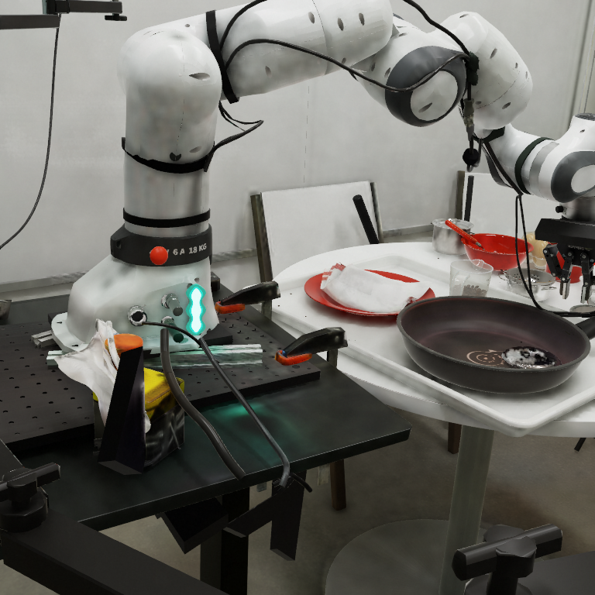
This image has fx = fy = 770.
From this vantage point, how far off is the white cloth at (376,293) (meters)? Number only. 1.50
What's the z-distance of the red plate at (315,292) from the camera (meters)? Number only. 1.51
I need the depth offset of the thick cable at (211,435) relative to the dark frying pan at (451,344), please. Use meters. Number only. -0.59
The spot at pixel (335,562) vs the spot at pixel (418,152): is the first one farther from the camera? No
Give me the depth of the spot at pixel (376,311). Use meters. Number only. 1.46
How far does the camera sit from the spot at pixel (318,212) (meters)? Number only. 2.40
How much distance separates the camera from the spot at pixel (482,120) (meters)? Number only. 1.14
